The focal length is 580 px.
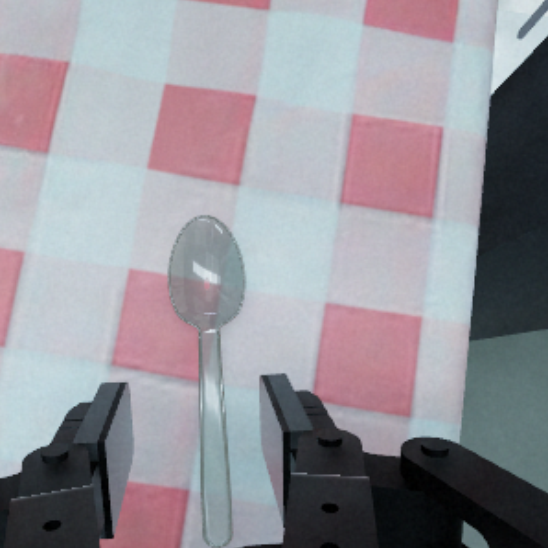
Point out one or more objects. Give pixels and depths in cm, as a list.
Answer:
- grey spoon (223, 265): 23.2 cm

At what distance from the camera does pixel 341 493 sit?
0.278 ft

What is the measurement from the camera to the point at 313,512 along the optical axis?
80 mm

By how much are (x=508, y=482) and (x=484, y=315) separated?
0.506 m

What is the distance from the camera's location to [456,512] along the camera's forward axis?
9.5 cm

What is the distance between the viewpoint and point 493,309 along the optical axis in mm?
546

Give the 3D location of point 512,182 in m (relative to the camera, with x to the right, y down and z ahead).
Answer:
(0.149, -0.056, 0.385)

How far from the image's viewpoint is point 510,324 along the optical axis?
1.934 ft

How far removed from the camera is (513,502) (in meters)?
0.092

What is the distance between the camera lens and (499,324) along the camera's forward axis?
602 mm

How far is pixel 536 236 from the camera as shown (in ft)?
1.137

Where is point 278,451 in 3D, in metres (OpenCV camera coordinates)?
(0.001, 0.039, 0.124)

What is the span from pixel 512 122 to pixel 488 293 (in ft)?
0.474
